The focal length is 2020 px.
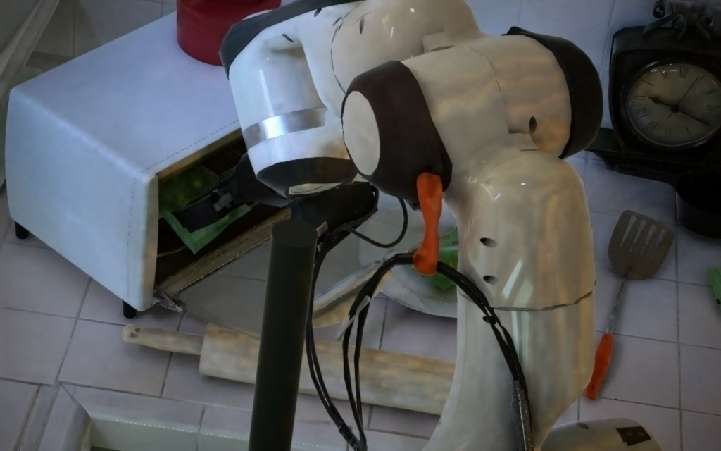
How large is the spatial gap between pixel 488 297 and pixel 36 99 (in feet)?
2.62

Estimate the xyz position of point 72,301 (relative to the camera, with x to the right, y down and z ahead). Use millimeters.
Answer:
(-321, 85, 2251)

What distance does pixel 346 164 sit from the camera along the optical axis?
198.9 centimetres

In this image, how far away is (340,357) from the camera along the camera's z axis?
2.14 meters

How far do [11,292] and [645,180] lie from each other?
2.668ft

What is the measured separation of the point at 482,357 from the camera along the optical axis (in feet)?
5.20

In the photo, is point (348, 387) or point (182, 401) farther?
point (182, 401)

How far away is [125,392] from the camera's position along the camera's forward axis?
7.043 feet

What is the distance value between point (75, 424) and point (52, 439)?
3.3cm

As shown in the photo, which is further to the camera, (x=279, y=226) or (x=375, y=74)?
(x=375, y=74)

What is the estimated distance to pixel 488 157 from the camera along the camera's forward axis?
1.57 m

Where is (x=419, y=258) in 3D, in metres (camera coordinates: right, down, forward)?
(0.046, 0.026, 1.577)

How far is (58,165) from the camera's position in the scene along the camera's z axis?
219.4cm

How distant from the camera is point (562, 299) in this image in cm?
156.1

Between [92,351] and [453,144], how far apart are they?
0.75 metres

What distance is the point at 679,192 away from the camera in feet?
8.16

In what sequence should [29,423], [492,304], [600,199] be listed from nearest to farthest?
[492,304]
[29,423]
[600,199]
